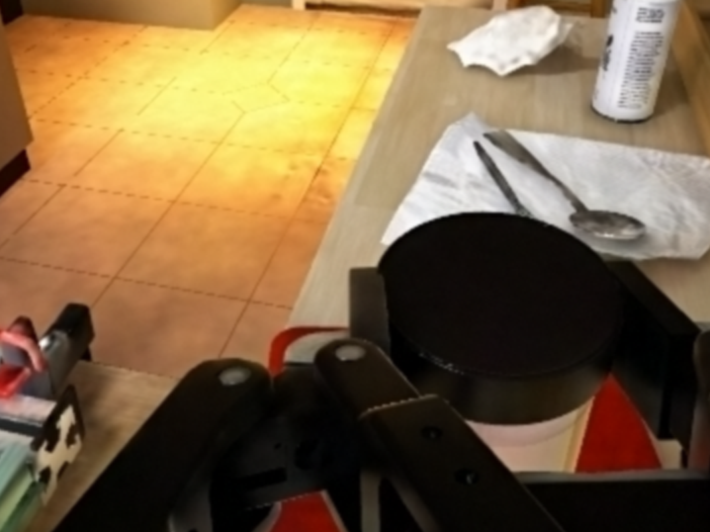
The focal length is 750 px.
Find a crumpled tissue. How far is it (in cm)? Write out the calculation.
Position in the image: (547, 29)
Opposite edges: (461, 57), (568, 21)
Apparent size = √((568 - 461)² + (57 - 21)²) = 113 px
Physical size ≈ 10.5 cm
Depth = focal length · physical size / apparent size = 750 · 10.5 / 113 = 69.7 cm
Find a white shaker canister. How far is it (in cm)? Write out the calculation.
Position in the image: (636, 73)
Opposite edges: (605, 41), (667, 57)
Apparent size = √((667 - 605)² + (57 - 41)²) = 64 px
Physical size ≈ 5.0 cm
Depth = focal length · physical size / apparent size = 750 · 5.0 / 64 = 58.6 cm
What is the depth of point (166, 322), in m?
1.76
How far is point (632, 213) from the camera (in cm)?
52.4
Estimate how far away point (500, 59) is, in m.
0.72
